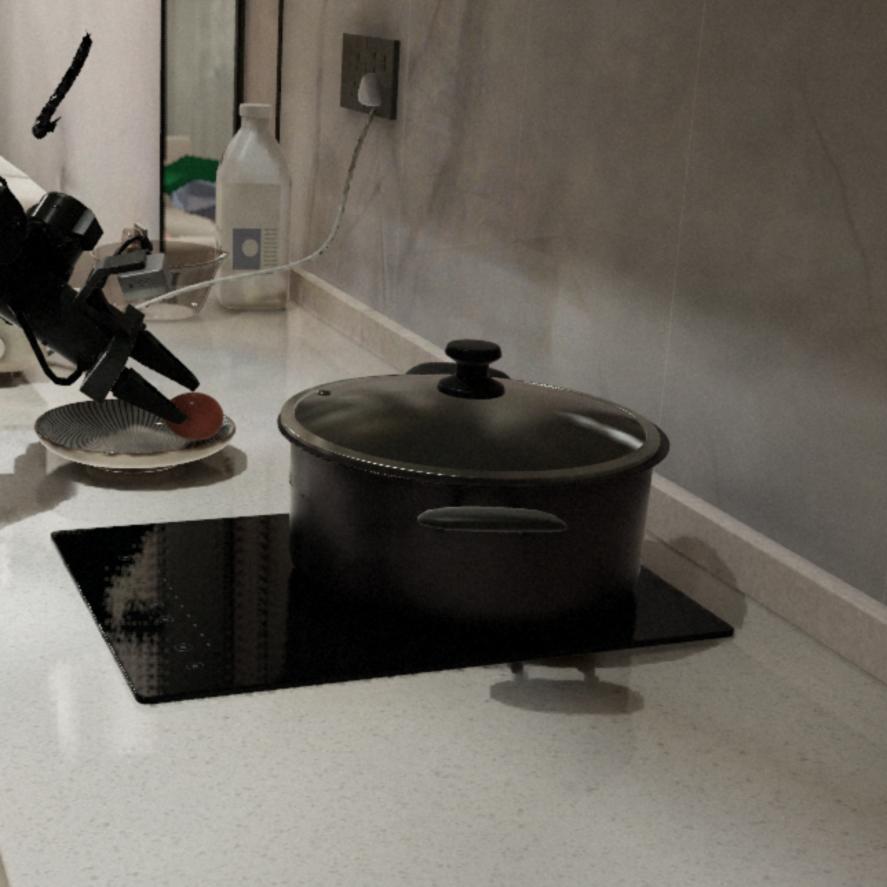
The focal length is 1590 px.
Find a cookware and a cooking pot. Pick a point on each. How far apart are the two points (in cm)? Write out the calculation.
Cookware: pixel (415, 424), depth ≈ 108.9 cm
Cooking pot: pixel (586, 530), depth ≈ 106.5 cm
Gap across the image ≈ 13.5 cm
Depth gap = 108.9 - 106.5 = 2.4 cm
Total distance = sqrt(gap across the image^2 + depth gap^2) = sqrt(13.5^2 + 2.4^2) = 13.7 cm
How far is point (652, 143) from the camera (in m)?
1.299
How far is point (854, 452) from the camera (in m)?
1.082
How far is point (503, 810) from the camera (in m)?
0.863
